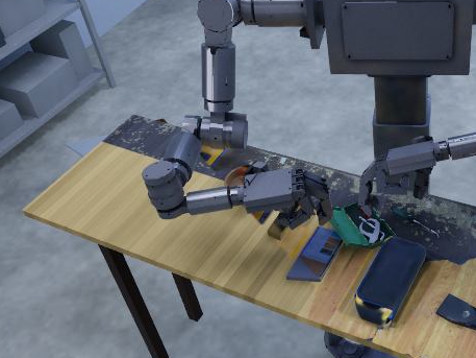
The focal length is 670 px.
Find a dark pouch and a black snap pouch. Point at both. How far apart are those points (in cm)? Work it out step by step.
Dark pouch: pixel (397, 281), depth: about 142.5 cm
Black snap pouch: pixel (456, 310), depth: about 140.8 cm
Difference in the image plane: about 13.7 cm
Depth difference = 142.5 - 140.8 = 1.7 cm
Straight-line distance = sqrt(difference in the image plane^2 + depth difference^2) = sqrt(13.7^2 + 1.7^2) = 13.8 cm
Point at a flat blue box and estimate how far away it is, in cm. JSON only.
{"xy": [311, 256], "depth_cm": 155.5}
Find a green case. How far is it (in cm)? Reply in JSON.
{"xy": [344, 217], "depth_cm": 163.9}
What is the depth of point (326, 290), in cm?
149.2
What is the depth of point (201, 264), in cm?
158.2
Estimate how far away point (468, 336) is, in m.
1.372
